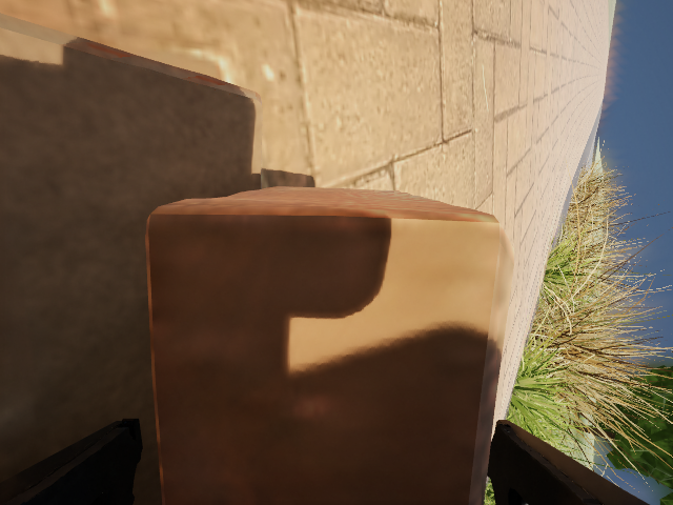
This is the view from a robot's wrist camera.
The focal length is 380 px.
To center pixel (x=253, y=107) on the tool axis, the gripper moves 0.021 m to the left and 0.075 m up.
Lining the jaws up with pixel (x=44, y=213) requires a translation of 0.056 m to the left and 0.053 m up.
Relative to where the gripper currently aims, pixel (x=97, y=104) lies 0.049 m to the left and 0.075 m up.
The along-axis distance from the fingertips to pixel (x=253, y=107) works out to 0.064 m.
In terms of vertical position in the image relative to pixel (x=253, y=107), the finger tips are further down.
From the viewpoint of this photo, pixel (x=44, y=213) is 0.080 m away.
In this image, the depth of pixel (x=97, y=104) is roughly 0.086 m.
